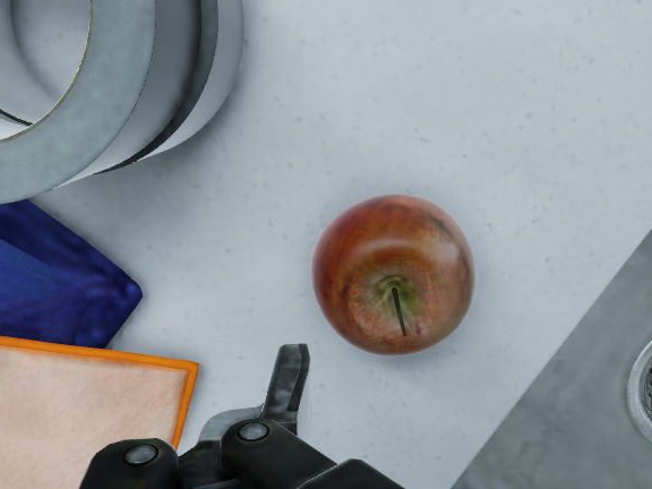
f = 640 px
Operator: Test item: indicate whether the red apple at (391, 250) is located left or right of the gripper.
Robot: left
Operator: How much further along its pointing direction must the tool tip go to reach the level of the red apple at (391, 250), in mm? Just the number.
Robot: 67
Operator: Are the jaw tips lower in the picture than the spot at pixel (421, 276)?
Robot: yes
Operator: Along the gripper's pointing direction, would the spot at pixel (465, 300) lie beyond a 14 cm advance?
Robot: no
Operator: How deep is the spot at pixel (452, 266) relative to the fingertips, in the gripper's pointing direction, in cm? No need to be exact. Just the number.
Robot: 7
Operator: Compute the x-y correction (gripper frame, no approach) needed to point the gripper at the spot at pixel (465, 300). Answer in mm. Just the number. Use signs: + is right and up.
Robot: (11, -13)
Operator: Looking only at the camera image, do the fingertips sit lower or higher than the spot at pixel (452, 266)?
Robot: lower
